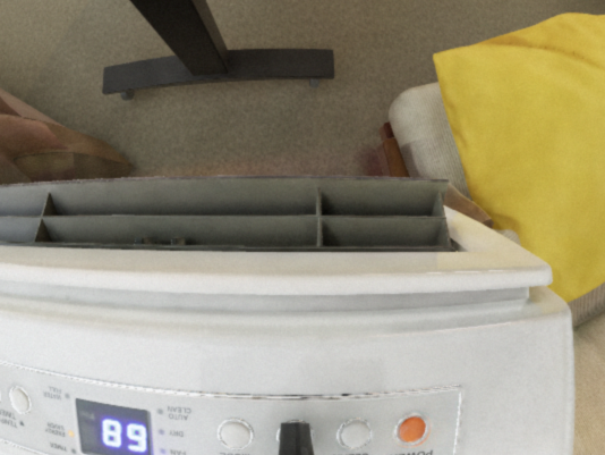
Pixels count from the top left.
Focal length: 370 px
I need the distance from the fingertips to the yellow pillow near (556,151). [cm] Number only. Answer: 44.4
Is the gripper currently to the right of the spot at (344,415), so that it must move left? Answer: nope
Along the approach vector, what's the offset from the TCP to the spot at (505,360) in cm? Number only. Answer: 1.0
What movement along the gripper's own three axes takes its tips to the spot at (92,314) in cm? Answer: left by 9.6 / up by 4.8 / forward by 1.9
